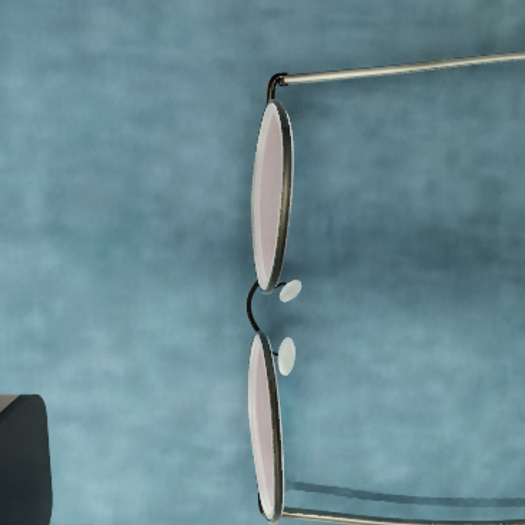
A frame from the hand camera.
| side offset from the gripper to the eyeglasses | 1.5 centimeters to the left |
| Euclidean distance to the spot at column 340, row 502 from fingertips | 13.7 centimeters |
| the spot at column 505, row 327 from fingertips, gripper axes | 6.1 centimeters to the right, 1.7 centimeters down, 11.2 centimeters forward |
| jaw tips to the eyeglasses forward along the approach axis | 7.2 centimeters |
